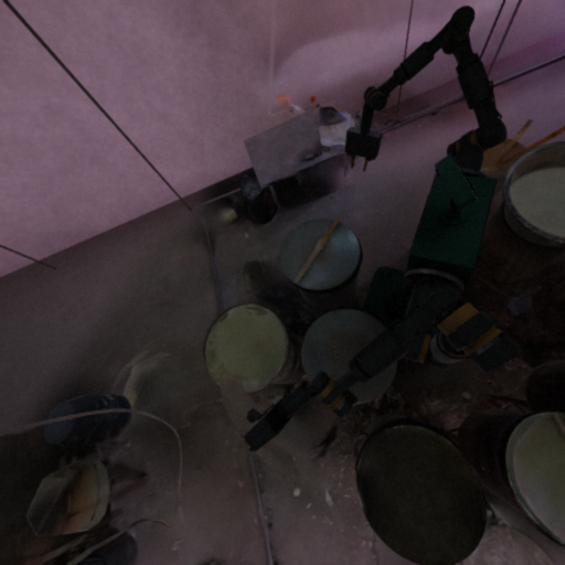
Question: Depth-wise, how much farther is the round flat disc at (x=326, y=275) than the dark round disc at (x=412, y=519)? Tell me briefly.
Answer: Depth difference is 39.0 centimeters.

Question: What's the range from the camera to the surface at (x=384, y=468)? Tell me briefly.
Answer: Approximately 97.7 centimeters.

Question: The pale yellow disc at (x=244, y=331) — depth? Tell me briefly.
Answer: The depth is 130.0 centimeters.

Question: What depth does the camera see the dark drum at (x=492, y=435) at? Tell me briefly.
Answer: Close to 104.8 centimeters.

